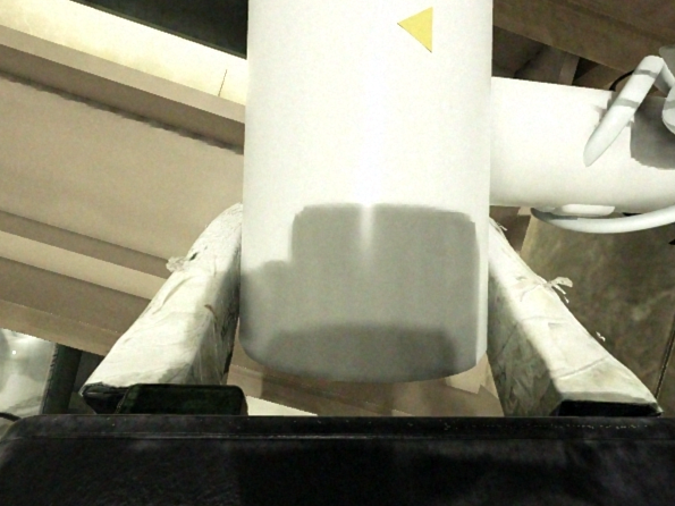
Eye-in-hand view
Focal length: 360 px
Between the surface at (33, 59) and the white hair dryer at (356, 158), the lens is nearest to the white hair dryer at (356, 158).
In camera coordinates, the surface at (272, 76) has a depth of 8.3 cm.
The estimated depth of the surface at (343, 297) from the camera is 7.4 cm.
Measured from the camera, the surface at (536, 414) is 7.3 cm away.
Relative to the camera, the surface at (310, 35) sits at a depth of 7.7 cm.
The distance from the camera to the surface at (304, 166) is 7.7 cm.
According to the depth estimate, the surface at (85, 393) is 6.4 cm from the camera.
